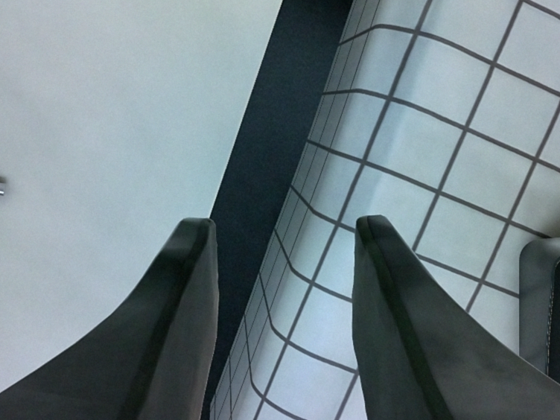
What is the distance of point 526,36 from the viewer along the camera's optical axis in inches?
13.91

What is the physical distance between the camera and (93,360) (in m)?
0.077

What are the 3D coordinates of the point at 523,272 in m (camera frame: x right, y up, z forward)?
(0.143, -0.037, 0.366)

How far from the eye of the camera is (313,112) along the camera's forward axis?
1093 millimetres

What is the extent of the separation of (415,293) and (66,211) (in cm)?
28.8

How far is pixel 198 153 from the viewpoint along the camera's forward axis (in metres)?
0.347

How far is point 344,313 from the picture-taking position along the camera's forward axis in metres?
0.366

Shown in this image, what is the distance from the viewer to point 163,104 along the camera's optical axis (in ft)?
1.122

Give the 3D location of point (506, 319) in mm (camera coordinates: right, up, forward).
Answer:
(137, -66, 376)

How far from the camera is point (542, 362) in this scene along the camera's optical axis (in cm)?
35.0

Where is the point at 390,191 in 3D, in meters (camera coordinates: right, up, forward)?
(0.064, 0.011, 0.358)

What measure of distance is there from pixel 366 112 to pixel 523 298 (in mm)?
144

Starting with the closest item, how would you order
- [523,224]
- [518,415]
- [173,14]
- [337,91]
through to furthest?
[518,415]
[173,14]
[523,224]
[337,91]

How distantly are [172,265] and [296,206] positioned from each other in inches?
13.83

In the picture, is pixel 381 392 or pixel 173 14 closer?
pixel 381 392

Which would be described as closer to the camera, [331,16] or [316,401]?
[316,401]

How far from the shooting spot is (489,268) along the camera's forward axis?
37.0 centimetres

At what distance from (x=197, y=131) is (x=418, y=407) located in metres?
0.289

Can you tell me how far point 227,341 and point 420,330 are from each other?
3.547ft

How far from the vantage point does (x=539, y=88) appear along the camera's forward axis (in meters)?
0.359

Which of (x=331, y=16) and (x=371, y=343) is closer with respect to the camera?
(x=371, y=343)

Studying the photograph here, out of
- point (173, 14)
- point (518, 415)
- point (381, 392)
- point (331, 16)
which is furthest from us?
point (331, 16)

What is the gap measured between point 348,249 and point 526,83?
14.0 cm
